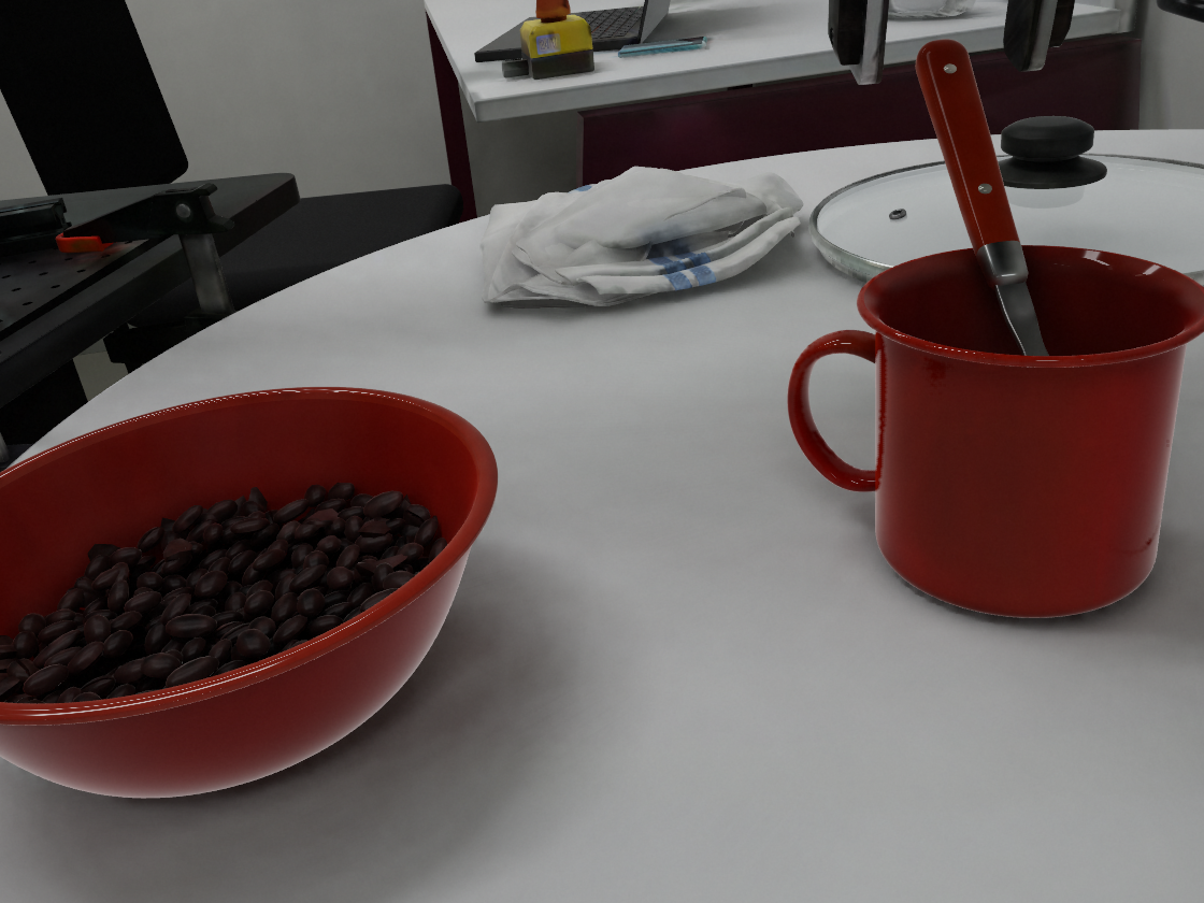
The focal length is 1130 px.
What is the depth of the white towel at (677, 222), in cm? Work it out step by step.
True size ≈ 19.2 cm
Opposite edges: (483, 266), (799, 196)
Size in pixels = √((799 - 483)² + (266 - 196)²) = 324 px
Distance = focal length · true size / size in pixels = 1130 · 19.2 / 324 = 67.0 cm
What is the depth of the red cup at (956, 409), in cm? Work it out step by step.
True size ≈ 10.8 cm
Opposite edges: (792, 370), (1169, 461)
Size in pixels = √((1169 - 792)² + (461 - 370)²) = 388 px
Distance = focal length · true size / size in pixels = 1130 · 10.8 / 388 = 31.5 cm
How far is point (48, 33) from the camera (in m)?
1.61
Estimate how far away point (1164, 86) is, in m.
1.32
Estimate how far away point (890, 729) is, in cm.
28.1
